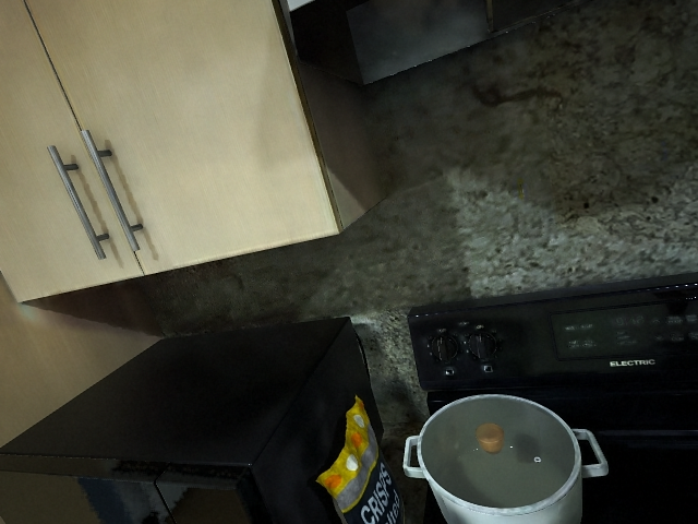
the depth at the snack bag near (375, 493)? Use a full sentence.
The snack bag near (375, 493) is at a depth of 59.0 cm.
the depth at the range knob near (446, 350)? Use a full sentence.
The range knob near (446, 350) is at a depth of 72.7 cm.
the depth at the spot at pixel (589, 4)? Use a full sentence.
The spot at pixel (589, 4) is at a depth of 59.7 cm.
the depth at the spot at pixel (197, 130)? Use a full sentence.
The spot at pixel (197, 130) is at a depth of 55.2 cm.
the depth at the spot at pixel (407, 165)? Use a full sentence.
The spot at pixel (407, 165) is at a depth of 76.7 cm.
the depth at the spot at pixel (485, 349)? Use a full sentence.
The spot at pixel (485, 349) is at a depth of 69.9 cm.
What's the camera's distance to the spot at pixel (248, 359)? Use a full sentence.
The distance from the camera to the spot at pixel (248, 359) is 79.3 cm.
